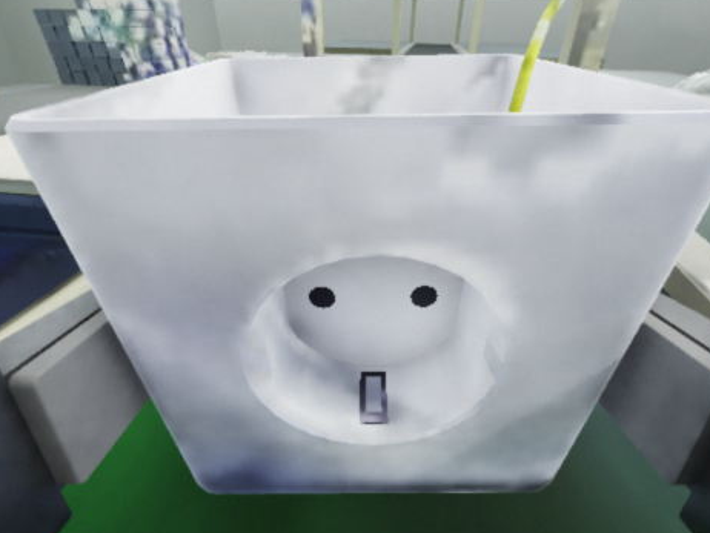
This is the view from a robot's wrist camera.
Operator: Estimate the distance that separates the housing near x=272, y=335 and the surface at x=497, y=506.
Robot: 153 mm
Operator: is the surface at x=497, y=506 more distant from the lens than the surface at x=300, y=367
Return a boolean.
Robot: True
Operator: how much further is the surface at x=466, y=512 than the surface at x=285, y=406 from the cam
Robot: 91 mm
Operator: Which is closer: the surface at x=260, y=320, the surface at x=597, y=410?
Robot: The surface at x=260, y=320
